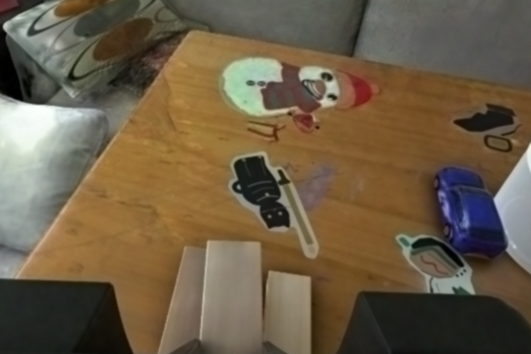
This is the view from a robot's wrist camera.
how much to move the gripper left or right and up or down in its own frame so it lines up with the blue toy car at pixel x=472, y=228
Right by 15.0 centimeters / down by 1.1 centimeters
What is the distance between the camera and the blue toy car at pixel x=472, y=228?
24.0 centimeters
